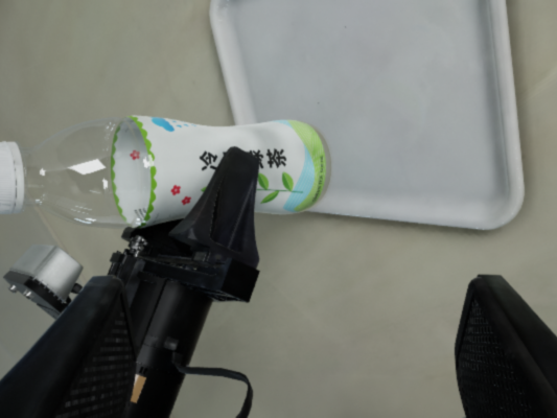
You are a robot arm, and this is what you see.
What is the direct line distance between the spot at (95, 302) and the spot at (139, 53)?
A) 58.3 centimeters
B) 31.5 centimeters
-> A
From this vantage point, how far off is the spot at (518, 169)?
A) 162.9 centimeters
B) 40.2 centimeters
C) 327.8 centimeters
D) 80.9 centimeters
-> B
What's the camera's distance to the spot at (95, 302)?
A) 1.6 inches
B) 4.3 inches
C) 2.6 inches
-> B
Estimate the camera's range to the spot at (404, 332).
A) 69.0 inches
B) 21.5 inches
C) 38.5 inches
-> B
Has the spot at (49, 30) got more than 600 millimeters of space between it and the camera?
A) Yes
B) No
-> A
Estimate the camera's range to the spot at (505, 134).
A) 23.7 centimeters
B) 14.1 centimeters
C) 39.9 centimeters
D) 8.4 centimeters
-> C
